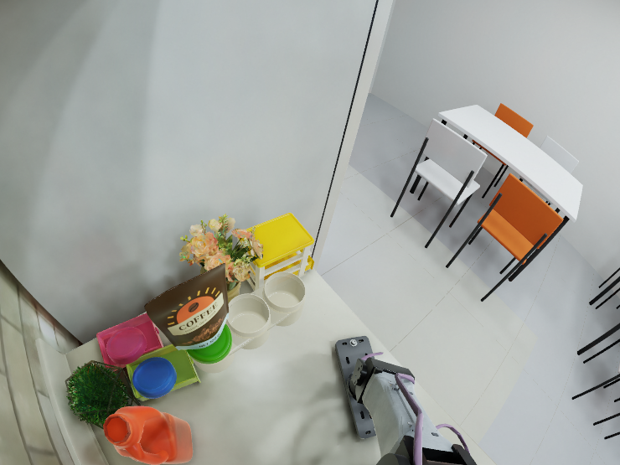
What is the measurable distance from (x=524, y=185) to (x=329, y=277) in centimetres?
123.9

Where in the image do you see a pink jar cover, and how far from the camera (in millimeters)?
[119,350], 453 millimeters

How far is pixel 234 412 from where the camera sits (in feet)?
1.51

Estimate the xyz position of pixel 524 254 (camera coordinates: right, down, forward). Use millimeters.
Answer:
(1308, 131, 1538)

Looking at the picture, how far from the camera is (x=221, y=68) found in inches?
15.78

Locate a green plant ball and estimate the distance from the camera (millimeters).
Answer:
(107, 396), 363 millimeters

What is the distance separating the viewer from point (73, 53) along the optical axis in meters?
0.24

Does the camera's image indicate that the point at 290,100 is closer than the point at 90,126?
No

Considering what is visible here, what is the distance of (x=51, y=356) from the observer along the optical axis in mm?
385

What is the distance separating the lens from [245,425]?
17.65 inches

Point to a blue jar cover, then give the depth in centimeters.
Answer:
[146,379], 43.6 centimeters

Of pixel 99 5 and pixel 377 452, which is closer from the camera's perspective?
pixel 99 5

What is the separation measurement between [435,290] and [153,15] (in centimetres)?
196.4

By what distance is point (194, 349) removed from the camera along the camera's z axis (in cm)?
44.6

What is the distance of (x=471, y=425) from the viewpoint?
4.127 ft

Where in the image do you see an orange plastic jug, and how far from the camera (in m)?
(158, 431), 0.303 m

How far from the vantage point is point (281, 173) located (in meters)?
0.67

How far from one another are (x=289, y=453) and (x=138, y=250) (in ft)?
1.53

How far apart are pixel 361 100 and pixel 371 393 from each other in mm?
616

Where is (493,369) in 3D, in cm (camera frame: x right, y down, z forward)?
(111.9, 83.4, 149.2)

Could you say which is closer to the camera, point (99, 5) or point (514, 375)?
point (99, 5)

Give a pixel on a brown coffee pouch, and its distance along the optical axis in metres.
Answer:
(177,314), 0.362 metres
